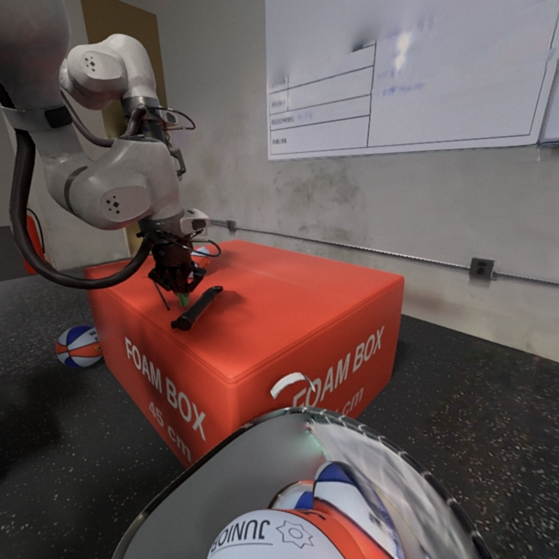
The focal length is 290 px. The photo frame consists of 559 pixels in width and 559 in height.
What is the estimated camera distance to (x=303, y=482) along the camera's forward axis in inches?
20.09

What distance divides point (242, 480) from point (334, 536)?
0.774 feet

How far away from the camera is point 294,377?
0.503 meters

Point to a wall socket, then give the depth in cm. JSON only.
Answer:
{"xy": [480, 270], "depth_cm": 130.6}

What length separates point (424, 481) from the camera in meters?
0.371

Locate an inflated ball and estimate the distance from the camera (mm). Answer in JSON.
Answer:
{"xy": [81, 346], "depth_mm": 1137}

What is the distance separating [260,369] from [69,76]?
2.455 feet

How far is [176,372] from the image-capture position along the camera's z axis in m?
0.638

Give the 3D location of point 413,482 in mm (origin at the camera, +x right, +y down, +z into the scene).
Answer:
(182, 274, 389)

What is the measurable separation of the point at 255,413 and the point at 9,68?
0.614 metres

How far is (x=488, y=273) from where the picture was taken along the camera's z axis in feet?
4.218

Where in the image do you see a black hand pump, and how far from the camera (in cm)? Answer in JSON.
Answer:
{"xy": [183, 323], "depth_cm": 62.3}

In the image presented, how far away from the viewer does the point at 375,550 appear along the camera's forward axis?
1.109 feet

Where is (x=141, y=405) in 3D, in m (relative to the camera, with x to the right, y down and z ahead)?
(-0.457, 0.418, 0.952)

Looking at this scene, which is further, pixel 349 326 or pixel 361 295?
pixel 361 295

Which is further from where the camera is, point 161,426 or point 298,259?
point 298,259

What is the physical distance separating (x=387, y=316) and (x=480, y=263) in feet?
2.286

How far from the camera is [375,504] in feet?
1.268

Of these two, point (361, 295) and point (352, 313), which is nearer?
point (352, 313)

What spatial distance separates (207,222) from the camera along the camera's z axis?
1.920 ft
